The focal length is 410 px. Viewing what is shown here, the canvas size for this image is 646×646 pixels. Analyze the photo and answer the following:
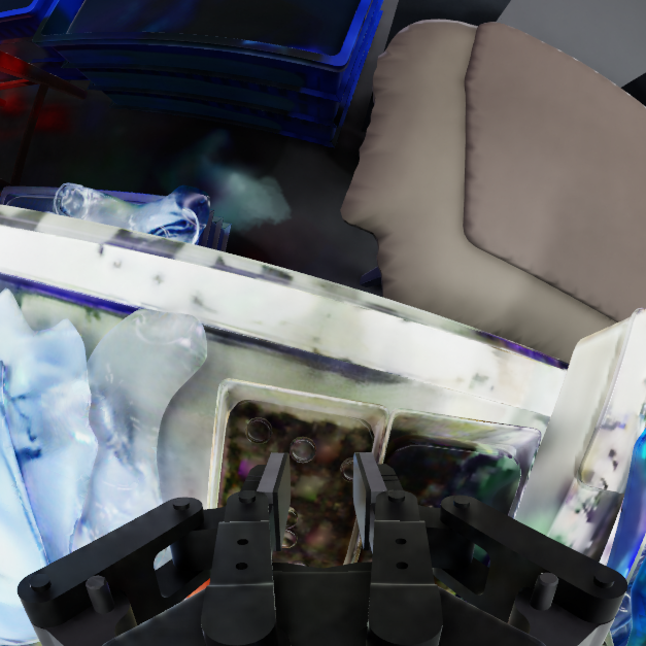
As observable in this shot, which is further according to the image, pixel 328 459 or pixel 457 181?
pixel 457 181

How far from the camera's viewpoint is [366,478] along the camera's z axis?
12.4 centimetres

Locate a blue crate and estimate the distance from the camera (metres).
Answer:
(311, 87), 0.733 metres

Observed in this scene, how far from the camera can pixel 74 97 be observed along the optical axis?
0.972m

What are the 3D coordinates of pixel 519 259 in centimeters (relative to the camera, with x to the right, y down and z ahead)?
(21.2, -7.3, 40.6)

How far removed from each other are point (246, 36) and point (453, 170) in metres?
0.548

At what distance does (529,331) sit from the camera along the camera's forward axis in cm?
44.0

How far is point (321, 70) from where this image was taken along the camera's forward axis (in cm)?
65.7

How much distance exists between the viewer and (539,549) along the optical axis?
0.075 metres

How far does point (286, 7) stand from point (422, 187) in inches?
22.67

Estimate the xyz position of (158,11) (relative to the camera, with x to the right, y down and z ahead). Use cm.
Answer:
(-34.5, -67.2, 64.8)

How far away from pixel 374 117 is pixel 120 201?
536mm

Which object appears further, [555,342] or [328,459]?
[555,342]

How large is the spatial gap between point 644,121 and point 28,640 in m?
0.893

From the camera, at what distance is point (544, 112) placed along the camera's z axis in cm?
39.7

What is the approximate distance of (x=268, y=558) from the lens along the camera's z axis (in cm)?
7.1

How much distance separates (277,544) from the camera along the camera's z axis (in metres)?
0.116
